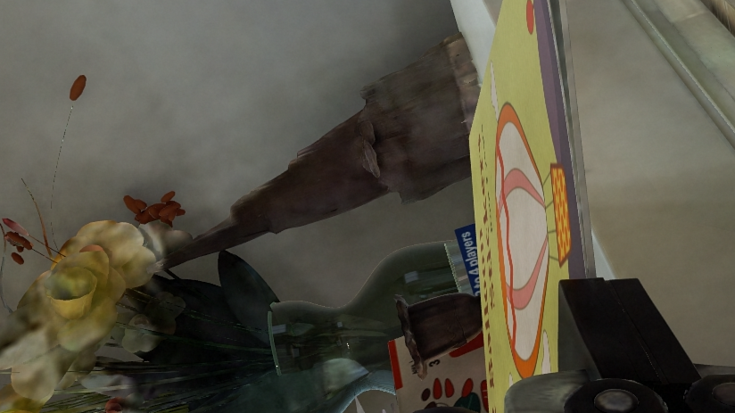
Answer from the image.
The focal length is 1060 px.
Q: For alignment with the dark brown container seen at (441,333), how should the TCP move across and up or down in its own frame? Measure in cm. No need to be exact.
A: 1 cm left, then 13 cm down.
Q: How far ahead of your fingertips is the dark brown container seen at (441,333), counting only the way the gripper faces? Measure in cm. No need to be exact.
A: 30 cm forward.
